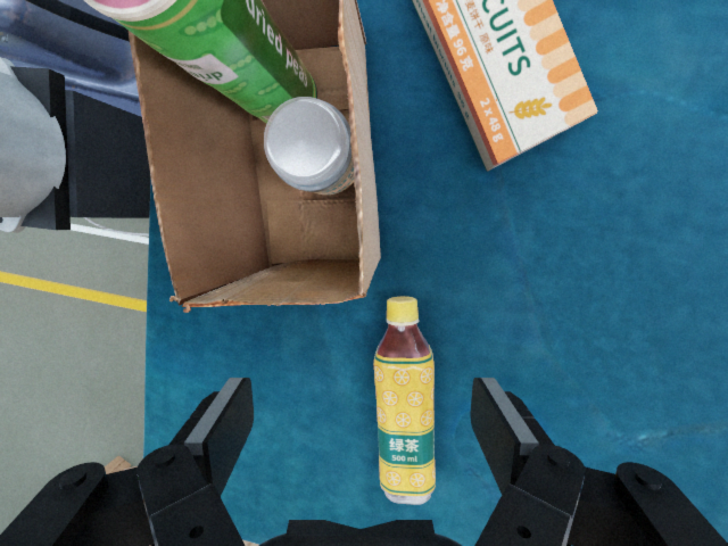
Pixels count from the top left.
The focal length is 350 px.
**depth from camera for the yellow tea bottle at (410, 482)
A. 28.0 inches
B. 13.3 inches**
B

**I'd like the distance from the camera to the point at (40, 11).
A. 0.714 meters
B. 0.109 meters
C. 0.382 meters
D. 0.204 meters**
C

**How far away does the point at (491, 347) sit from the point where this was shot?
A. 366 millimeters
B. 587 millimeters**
A

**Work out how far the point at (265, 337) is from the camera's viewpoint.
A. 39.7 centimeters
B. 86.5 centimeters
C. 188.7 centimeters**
A

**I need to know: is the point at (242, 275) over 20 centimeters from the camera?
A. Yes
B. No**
A

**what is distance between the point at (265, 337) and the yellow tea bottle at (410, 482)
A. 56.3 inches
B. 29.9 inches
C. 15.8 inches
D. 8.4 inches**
D

